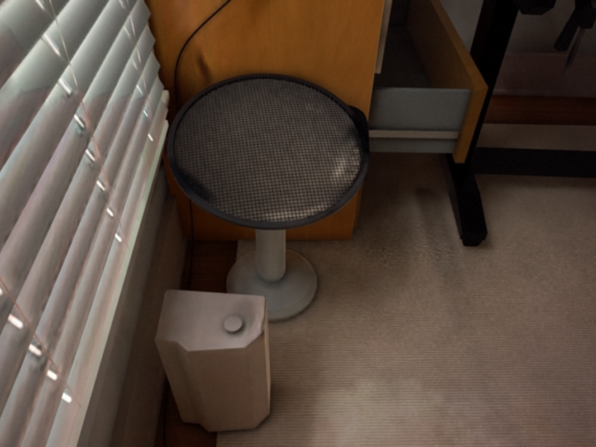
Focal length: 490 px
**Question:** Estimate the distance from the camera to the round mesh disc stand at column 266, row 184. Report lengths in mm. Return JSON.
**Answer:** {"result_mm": 988}

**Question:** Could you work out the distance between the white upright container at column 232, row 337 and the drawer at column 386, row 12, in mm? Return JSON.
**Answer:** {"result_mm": 662}

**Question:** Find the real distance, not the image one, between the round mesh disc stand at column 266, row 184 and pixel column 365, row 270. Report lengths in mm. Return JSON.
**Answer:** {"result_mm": 446}

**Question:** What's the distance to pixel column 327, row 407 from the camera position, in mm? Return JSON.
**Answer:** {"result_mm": 1037}

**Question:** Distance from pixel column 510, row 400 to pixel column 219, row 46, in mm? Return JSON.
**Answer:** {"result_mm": 957}

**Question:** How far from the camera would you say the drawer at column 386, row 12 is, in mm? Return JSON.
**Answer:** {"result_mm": 941}

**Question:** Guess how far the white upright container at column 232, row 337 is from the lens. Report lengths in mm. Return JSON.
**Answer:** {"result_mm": 797}

